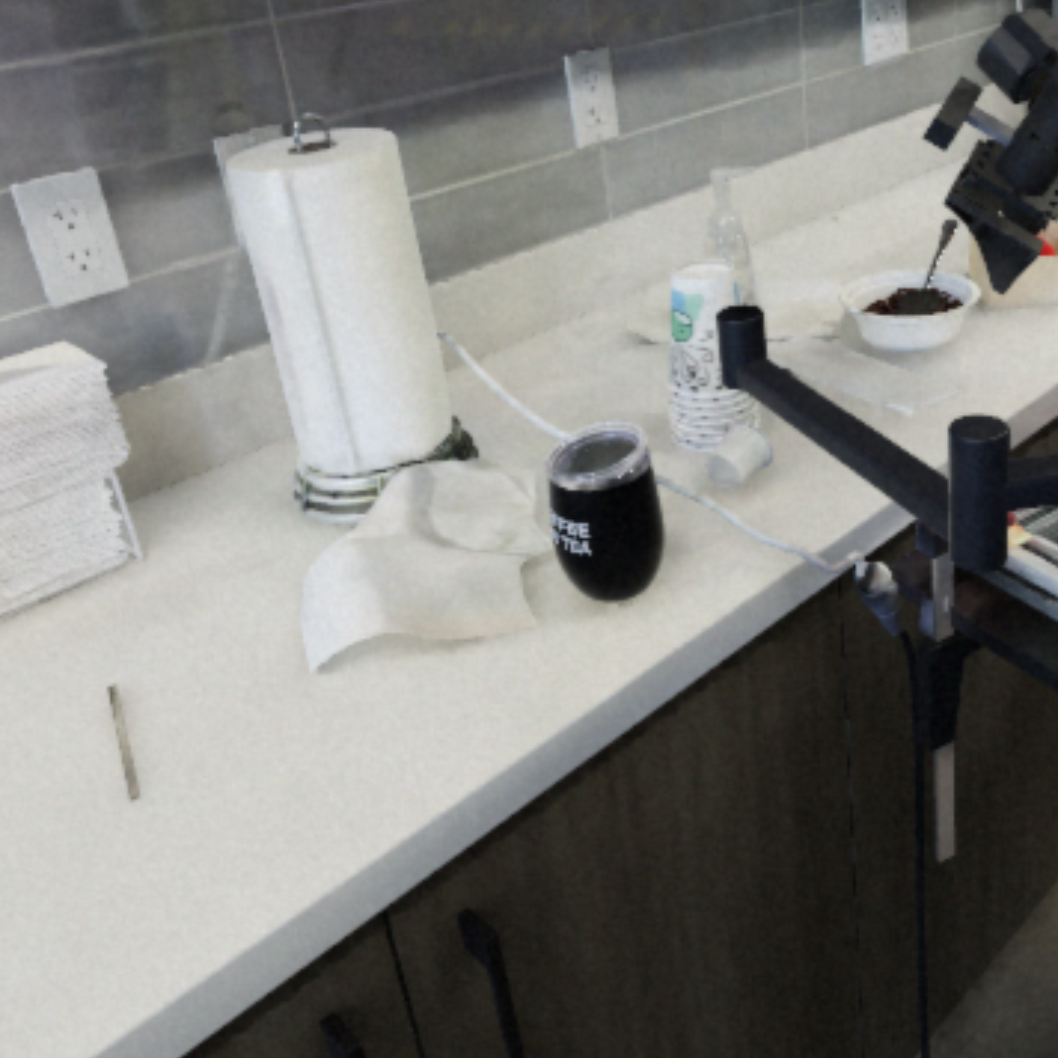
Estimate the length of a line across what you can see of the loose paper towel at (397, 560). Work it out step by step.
Real span ≈ 19.5 cm
Edges: (306, 578), (543, 532)
Span in pixels = √((543 - 306)² + (578 - 532)²) = 241 px
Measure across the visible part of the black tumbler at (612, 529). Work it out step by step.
Real span ≈ 8.5 cm
Edges: (553, 544), (662, 518)
Span in pixels = √((662 - 553)² + (544 - 518)²) = 112 px
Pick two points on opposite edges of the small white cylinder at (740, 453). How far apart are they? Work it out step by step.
Real span ≈ 6.4 cm
Edges: (713, 481), (763, 431)
Span in pixels = √((763 - 713)² + (481 - 431)²) = 71 px
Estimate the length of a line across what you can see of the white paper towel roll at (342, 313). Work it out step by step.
Real span ≈ 31.9 cm
Edges: (294, 128), (387, 484)
Span in pixels = √((387 - 294)² + (484 - 128)²) = 368 px
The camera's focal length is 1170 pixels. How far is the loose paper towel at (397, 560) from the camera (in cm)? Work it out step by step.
Distance = focal length · real span / span in pixels = 1170 · 19.5 / 241 = 94.7 cm
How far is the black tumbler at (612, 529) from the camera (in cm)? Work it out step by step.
Distance = focal length · real span / span in pixels = 1170 · 8.5 / 112 = 88.8 cm
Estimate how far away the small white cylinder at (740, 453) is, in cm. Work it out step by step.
Distance = focal length · real span / span in pixels = 1170 · 6.4 / 71 = 105.5 cm
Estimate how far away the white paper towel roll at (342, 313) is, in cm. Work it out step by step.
Distance = focal length · real span / span in pixels = 1170 · 31.9 / 368 = 101.4 cm
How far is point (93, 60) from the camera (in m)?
1.04
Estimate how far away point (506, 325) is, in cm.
142.5
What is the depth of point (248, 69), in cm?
113.9
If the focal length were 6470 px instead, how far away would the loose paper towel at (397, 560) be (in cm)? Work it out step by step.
Distance = focal length · real span / span in pixels = 6470 · 19.5 / 241 = 523.5 cm
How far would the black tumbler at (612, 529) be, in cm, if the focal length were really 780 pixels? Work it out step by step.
Distance = focal length · real span / span in pixels = 780 · 8.5 / 112 = 59.2 cm
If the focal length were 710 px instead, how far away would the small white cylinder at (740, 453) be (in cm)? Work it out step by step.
Distance = focal length · real span / span in pixels = 710 · 6.4 / 71 = 64.0 cm
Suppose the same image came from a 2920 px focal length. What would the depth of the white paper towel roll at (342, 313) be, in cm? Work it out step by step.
Distance = focal length · real span / span in pixels = 2920 · 31.9 / 368 = 253.1 cm
